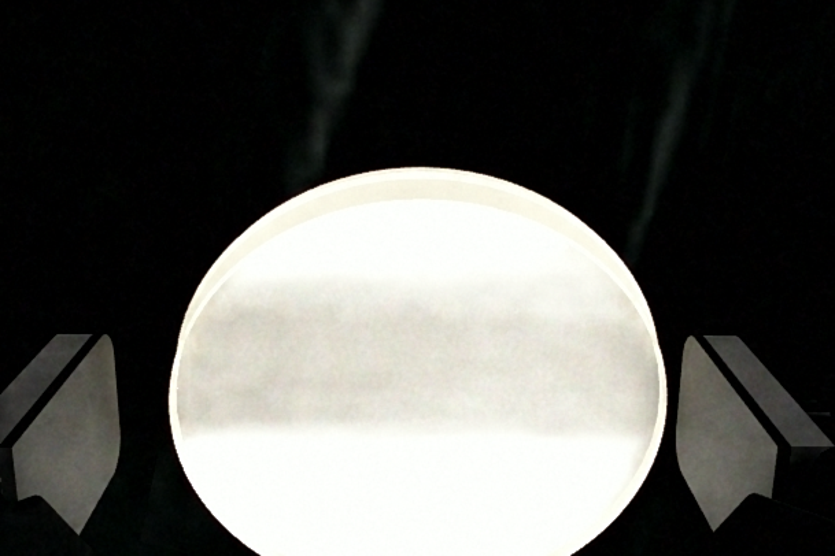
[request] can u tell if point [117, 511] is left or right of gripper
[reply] Point [117, 511]? left.
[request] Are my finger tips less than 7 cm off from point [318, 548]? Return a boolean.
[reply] true
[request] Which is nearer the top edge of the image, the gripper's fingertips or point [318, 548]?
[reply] The gripper's fingertips are nearer the top of the image than point [318, 548].
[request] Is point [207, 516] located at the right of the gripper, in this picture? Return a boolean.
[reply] false
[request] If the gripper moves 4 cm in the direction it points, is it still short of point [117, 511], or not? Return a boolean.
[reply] false
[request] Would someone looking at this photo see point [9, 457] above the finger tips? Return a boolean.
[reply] False.
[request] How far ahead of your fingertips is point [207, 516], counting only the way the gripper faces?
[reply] That'd be 16 mm.
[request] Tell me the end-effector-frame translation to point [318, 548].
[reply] You'd move 14 mm left, 34 mm down and 5 mm forward.
